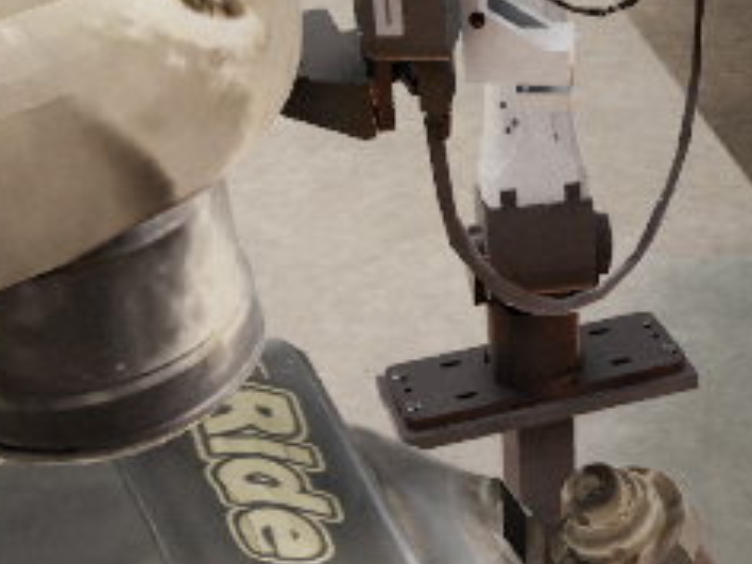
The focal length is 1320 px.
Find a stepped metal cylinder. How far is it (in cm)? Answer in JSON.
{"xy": [591, 543], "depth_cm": 51.8}
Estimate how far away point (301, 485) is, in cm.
47.0
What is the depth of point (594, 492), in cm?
52.1
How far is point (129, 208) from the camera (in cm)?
33.2
